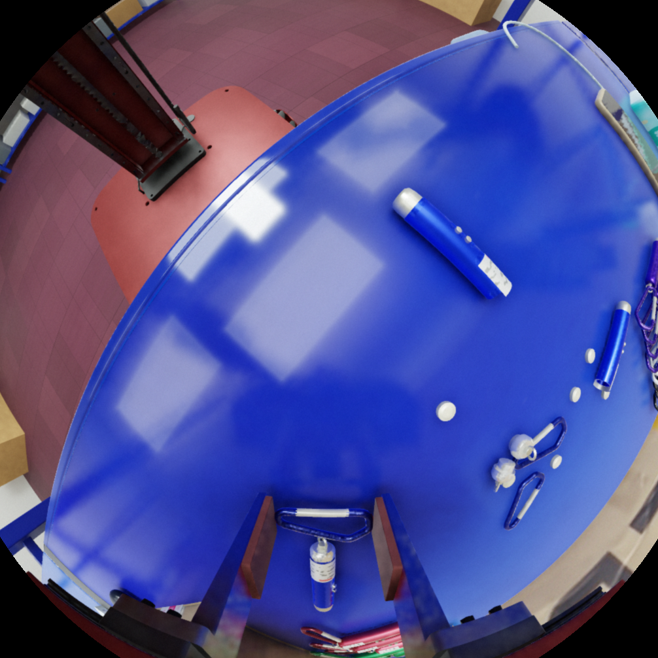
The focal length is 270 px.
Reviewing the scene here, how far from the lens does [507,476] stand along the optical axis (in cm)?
9.9

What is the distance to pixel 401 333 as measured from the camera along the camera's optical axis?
10.9 cm

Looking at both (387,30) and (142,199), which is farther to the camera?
(387,30)

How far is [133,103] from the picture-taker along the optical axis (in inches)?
10.75

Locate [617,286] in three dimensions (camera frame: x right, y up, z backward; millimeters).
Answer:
(202, 30, -108)

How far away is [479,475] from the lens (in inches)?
4.39

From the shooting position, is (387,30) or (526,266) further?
(387,30)

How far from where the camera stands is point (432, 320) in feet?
0.357

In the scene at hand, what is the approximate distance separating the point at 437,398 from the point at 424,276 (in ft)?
0.177

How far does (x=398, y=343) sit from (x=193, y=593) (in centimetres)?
24.0

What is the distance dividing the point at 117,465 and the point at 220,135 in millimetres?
657

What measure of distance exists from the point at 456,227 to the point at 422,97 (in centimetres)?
8.9

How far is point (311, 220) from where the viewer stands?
0.351 ft

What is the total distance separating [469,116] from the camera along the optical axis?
105 mm

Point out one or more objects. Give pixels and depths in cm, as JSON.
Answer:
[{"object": "blue carabiner clip", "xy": [312, 513], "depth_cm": 9.7}, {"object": "blue pen light", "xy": [437, 231], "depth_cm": 9.6}]

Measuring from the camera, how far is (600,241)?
0.107 m

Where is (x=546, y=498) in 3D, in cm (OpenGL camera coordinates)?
(14.7, -11.5, -11.3)

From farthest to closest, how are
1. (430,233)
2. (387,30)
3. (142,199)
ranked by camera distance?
(387,30) > (142,199) > (430,233)
